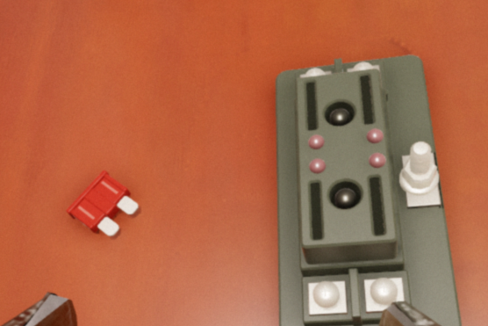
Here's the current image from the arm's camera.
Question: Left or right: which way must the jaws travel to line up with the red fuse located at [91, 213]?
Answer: left

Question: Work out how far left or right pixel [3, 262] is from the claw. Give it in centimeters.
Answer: left 7.6 cm

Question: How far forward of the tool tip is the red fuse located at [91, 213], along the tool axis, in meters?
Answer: 0.065 m

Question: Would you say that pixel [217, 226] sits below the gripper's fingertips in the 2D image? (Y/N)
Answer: N

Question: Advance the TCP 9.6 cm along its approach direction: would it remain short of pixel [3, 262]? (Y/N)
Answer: N

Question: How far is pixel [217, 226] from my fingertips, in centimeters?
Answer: 7.4 cm

